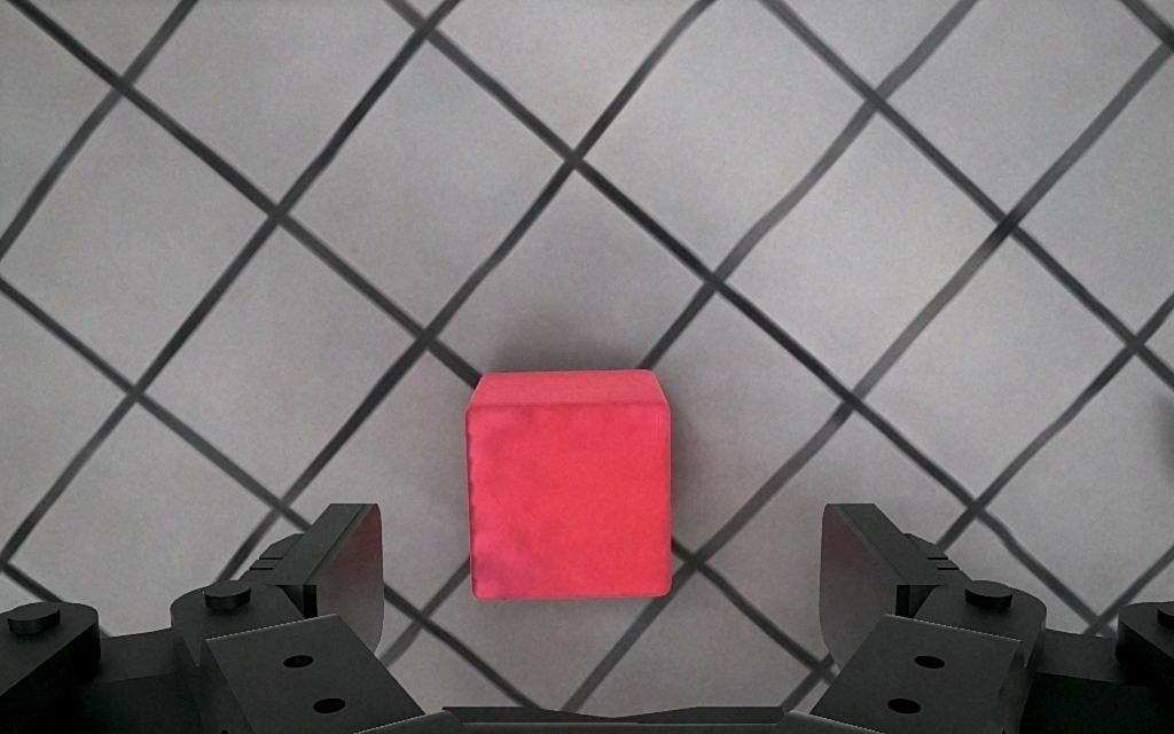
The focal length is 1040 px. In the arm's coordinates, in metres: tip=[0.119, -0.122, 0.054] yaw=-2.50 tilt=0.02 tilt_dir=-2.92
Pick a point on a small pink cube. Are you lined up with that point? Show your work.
Small pink cube: at (558, 435)
Where the gripper would land: (598, 520)
Offset right in the image: about -0.007 m
Offset up in the image: about 0.015 m
Image right, in the arm's axes = (cos(yaw), sin(yaw)) = (cos(-2.50), sin(-2.50)) = (-0.801, -0.598)
Image up, in the arm's axes = (-sin(yaw), cos(yaw)) = (0.598, -0.801)
Move = offset right * image right + offset up * image up = -0.007 * (-0.801, -0.598) + 0.015 * (0.598, -0.801) = (0.015, -0.008) m
Goal = tip + move = (0.119, -0.122) + (0.015, -0.008) = (0.134, -0.130) m
Distance to move = sqrt(0.015^2 + (-0.008)^2) = 0.017 m
Lined up (within 0.02 m)? 0.017 < 0.02, so yes
